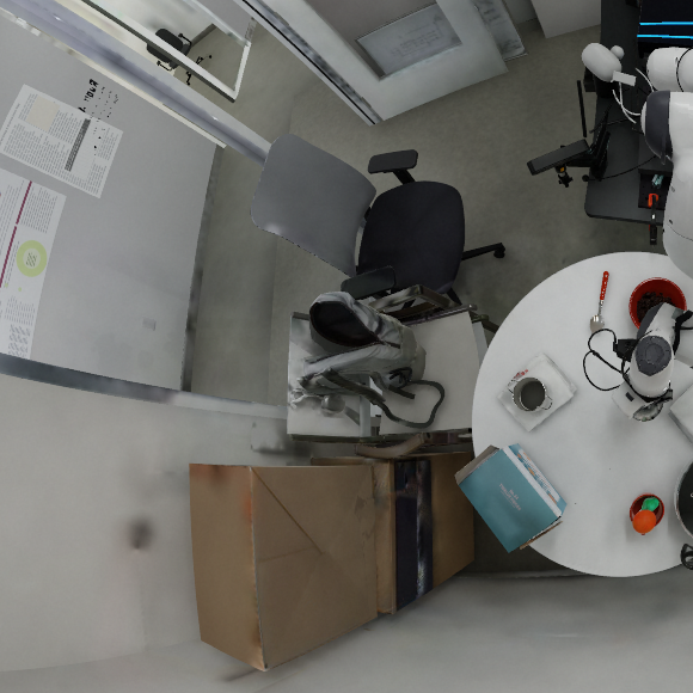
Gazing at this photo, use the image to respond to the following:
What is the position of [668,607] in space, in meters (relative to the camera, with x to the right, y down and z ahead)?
(0.980, 0.850, 0.951)

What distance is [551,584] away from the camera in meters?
1.497

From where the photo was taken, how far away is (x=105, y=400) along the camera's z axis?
1096mm

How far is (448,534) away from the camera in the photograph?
1661 millimetres

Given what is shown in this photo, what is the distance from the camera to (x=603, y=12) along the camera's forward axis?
1.102 metres

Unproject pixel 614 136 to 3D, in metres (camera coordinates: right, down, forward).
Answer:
(0.805, -0.621, 1.044)

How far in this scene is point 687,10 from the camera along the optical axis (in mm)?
830

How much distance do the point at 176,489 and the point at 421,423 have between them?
846 mm

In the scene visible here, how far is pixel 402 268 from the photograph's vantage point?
5.633ft

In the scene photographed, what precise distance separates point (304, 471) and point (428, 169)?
198.2 cm

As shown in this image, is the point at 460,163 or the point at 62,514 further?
the point at 460,163

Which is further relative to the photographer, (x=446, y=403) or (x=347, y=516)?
(x=446, y=403)

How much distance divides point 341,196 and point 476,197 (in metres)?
0.868

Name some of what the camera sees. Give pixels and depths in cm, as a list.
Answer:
- blue box (508,473): 99.4 cm
- office chair (323,202): 170.6 cm
- backpack (349,333): 137.5 cm

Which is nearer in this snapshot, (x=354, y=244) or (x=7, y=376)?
(x=7, y=376)

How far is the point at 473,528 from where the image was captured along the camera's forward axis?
74.47 inches

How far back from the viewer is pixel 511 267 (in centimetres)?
202.3

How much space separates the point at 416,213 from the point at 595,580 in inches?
67.22
